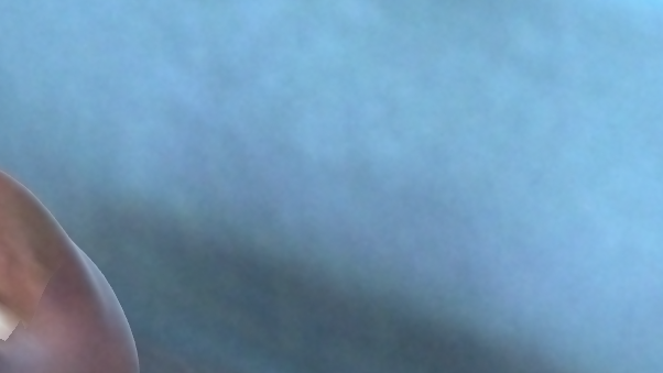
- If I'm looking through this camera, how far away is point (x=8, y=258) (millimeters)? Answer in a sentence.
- Point (x=8, y=258) is at a depth of 477 mm.
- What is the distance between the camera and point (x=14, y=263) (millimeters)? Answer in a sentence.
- The range from the camera to point (x=14, y=263) is 477 mm.
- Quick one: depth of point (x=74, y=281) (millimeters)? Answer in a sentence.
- From where the picture was taken, point (x=74, y=281) is about 481 mm away.
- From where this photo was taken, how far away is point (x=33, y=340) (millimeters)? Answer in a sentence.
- The depth of point (x=33, y=340) is 474 mm.
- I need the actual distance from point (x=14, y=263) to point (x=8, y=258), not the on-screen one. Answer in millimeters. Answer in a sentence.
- Going straight from point (x=14, y=263) to point (x=8, y=258) covers 1 mm.
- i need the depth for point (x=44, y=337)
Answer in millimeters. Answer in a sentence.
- The z-distance from the camera to point (x=44, y=337) is 475 mm.
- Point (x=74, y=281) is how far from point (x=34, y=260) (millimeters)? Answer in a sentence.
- A straight line from point (x=34, y=260) to point (x=74, y=281) would be 6 mm long.
